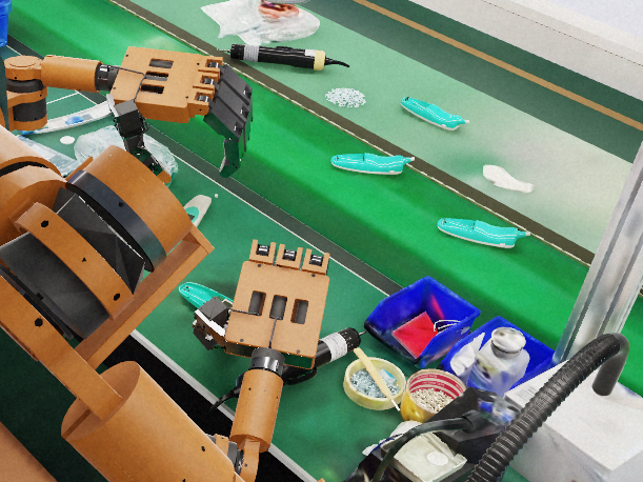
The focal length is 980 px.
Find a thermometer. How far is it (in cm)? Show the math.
Position in the image: (450, 120)
Endpoints: (401, 100), (459, 125)
Size in pixels = √((459 - 401)² + (125 - 100)²) = 63 px
Real size ≈ 13.4 cm
Distance = focal length × real size / size in pixels = 980 × 13.4 / 63 = 208.4 cm
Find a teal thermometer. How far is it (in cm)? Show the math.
Position in the image: (370, 160)
Endpoints: (331, 160), (402, 166)
Size in pixels = √((402 - 331)² + (166 - 160)²) = 71 px
Real size ≈ 13.0 cm
Distance = focal length × real size / size in pixels = 980 × 13.0 / 71 = 179.4 cm
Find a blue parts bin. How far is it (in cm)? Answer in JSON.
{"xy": [414, 298], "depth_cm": 146.0}
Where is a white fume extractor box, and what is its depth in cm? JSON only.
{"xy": [563, 447], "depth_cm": 117.6}
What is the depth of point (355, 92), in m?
2.055
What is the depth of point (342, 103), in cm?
201.3
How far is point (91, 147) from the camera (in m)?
1.706
